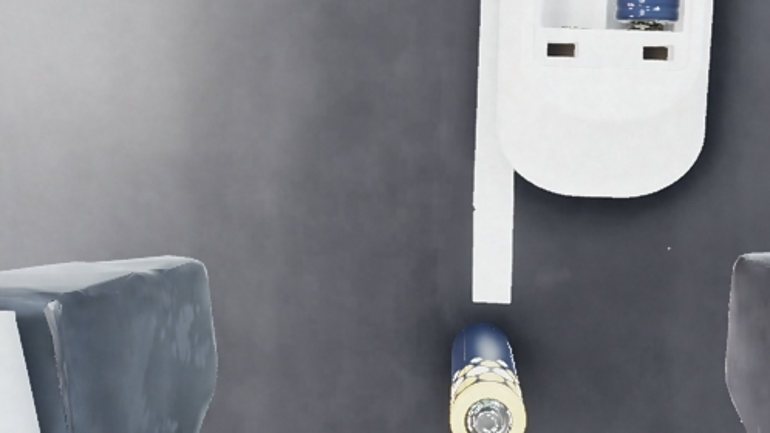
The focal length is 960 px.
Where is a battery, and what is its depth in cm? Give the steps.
Pixel: (492, 375)
Edge pixels: (451, 387), (519, 387)
Span in pixels = 519 - 451 = 68 px
True span: about 1.4 cm
Distance = focal length * true span / span in pixels = 960 * 1.4 / 68 = 19.8 cm
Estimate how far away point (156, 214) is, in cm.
22.9
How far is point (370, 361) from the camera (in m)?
0.232
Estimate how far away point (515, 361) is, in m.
0.232
